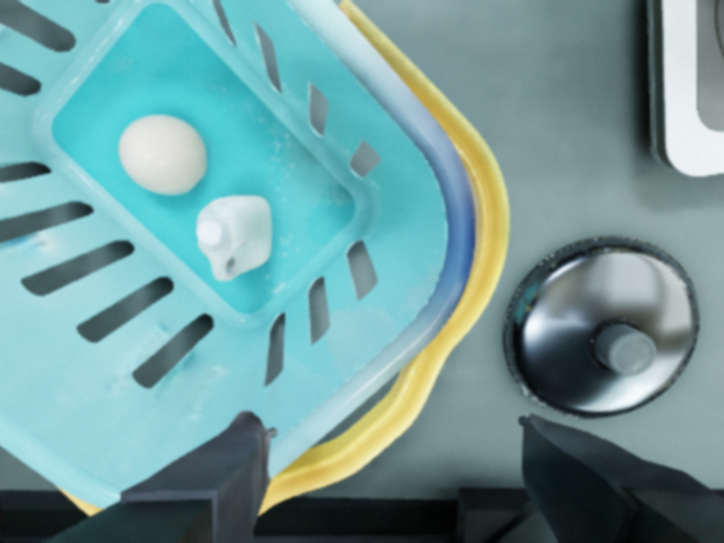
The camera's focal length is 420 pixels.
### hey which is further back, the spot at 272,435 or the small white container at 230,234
small white container at 230,234

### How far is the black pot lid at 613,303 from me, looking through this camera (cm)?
24.9

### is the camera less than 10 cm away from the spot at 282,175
No.

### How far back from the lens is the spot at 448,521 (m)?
0.305

